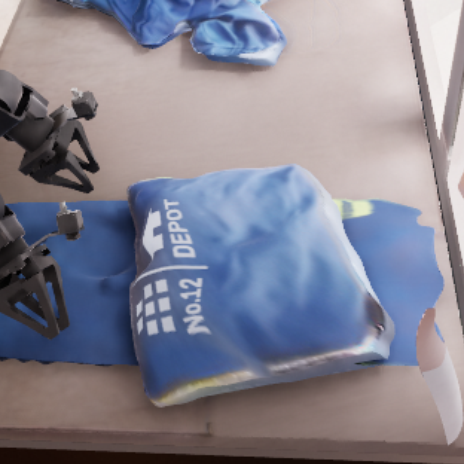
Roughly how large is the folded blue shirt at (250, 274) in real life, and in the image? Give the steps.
True span ≈ 29.4 cm
Opposite edges: (129, 298), (357, 254)
Span in the image = sqrt((357 - 129)^2 + (298 - 254)^2) = 232 px
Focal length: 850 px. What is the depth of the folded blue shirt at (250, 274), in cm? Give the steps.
Distance = focal length * true span / span in the image = 850 * 29.4 / 232 = 107.7 cm
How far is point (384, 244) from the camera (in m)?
1.119
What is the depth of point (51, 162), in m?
1.153
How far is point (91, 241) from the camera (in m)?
1.197
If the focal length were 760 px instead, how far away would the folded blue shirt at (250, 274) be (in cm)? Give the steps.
Distance = focal length * true span / span in the image = 760 * 29.4 / 232 = 96.3 cm
